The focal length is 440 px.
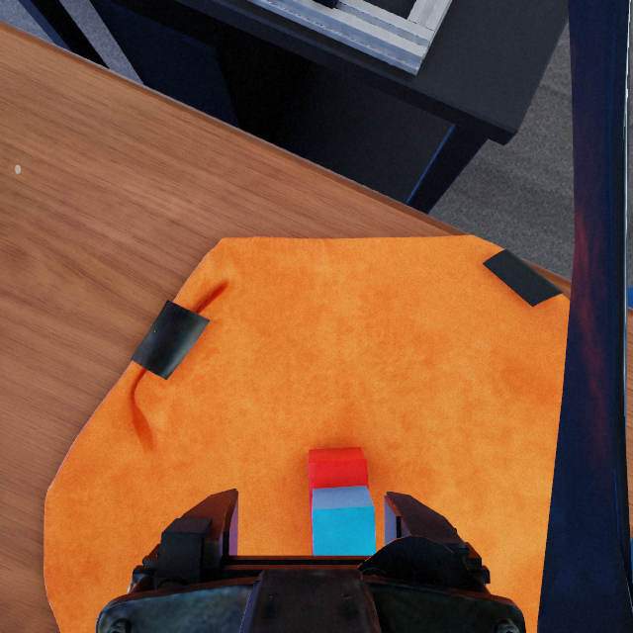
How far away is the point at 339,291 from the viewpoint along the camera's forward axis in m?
0.251

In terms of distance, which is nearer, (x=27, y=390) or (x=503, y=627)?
(x=503, y=627)

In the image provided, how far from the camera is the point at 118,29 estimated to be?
53.8 centimetres

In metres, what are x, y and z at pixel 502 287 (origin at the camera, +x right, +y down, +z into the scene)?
(0.105, -0.016, 0.250)

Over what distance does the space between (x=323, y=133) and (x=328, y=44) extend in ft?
1.757

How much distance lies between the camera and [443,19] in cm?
31.6

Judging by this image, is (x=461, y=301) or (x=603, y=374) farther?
(x=461, y=301)

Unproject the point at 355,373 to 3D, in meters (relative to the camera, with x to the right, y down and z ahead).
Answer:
(0.022, 0.032, 0.248)

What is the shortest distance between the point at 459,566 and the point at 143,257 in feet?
0.719

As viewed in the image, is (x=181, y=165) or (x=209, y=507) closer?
(x=209, y=507)

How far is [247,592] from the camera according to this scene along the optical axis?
104mm

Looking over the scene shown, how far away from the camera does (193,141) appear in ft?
0.856

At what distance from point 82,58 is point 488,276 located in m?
0.273

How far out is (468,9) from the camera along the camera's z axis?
0.317 metres

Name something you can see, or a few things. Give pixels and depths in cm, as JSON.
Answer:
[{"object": "red block", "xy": [329, 465], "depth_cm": 21.5}]

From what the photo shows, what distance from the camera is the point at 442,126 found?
830 mm

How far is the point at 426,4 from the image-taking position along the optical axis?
11.72 inches

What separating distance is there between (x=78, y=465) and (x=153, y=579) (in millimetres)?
144
